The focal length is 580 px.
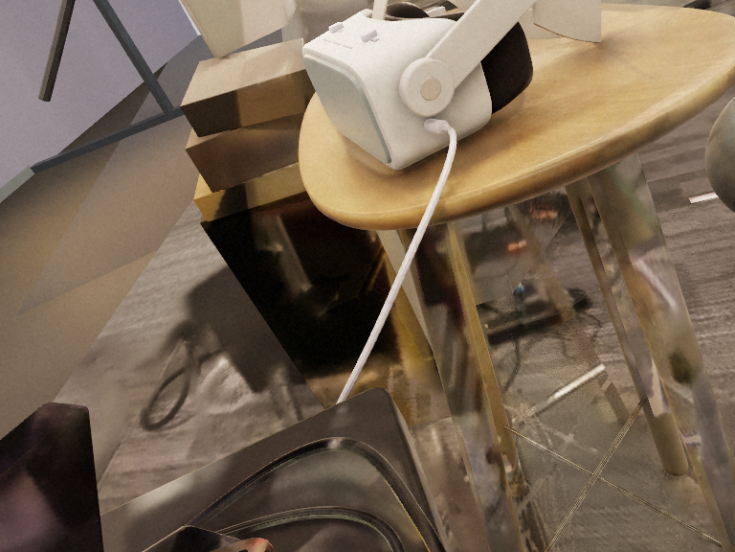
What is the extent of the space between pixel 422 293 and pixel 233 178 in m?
0.47

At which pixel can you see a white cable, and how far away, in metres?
(434, 126), 0.363 metres

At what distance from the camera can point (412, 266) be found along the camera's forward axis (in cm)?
45.5

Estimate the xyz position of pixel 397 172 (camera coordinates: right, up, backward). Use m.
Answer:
(0.021, 0.072, -0.402)

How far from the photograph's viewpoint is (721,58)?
31.4 centimetres

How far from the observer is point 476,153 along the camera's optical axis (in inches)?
14.41

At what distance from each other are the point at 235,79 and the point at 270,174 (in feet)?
0.45

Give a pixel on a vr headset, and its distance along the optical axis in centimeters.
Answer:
(366,78), 35.0 centimeters

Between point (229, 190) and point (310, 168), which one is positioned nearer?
point (310, 168)

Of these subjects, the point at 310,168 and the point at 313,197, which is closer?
the point at 313,197

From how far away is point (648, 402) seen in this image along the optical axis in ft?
2.67

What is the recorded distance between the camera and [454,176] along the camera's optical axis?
347 mm

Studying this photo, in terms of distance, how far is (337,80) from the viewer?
15.44 inches

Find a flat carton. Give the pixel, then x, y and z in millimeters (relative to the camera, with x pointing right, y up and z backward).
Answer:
(227, 199), at (-207, 112, -858)

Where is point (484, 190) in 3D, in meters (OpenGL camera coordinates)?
(0.062, 0.045, -0.306)

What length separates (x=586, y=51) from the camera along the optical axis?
44.1cm

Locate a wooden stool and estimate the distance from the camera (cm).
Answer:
[574,139], 30.7 cm

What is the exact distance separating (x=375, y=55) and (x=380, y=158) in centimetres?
7.0

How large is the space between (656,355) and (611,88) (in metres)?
0.24

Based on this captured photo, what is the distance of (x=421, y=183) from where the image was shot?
36.4cm

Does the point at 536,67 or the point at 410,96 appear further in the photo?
the point at 536,67
